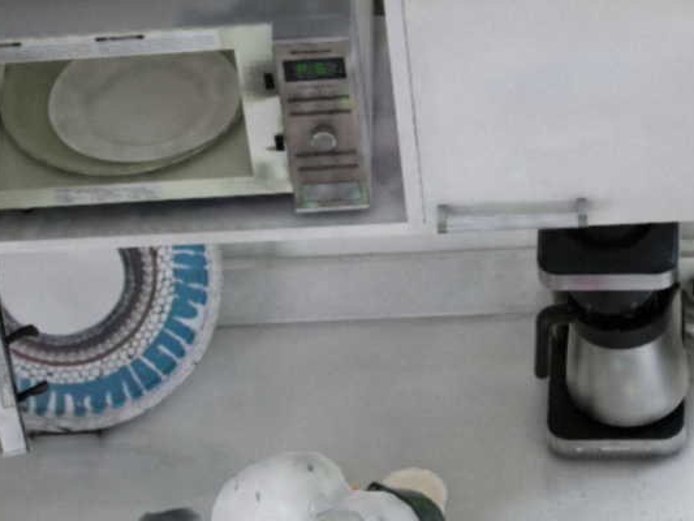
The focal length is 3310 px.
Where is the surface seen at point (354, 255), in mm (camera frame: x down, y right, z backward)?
(-6, 10, -4358)

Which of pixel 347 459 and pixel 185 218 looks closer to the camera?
pixel 185 218

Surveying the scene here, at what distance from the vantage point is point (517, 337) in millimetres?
4369

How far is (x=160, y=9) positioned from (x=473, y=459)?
845 mm

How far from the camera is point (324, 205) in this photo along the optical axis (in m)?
3.80

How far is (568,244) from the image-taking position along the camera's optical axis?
13.114 feet

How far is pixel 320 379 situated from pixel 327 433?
3.79 inches

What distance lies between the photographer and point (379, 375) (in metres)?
4.34

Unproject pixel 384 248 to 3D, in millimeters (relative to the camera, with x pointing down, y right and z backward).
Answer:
(-16, 50, -4353)

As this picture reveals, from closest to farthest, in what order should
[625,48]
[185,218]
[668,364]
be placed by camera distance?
1. [625,48]
2. [185,218]
3. [668,364]

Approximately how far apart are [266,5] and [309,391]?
0.81 m

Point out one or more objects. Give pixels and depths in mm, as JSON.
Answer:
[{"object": "steel coffee carafe", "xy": [652, 387], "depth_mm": 4137}]

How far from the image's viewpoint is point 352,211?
150.37 inches

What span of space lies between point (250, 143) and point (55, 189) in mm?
240

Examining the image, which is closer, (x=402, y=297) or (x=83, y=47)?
(x=83, y=47)

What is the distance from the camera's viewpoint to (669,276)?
3.97 meters

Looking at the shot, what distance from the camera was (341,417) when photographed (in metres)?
4.30

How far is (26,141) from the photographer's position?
3.87 m
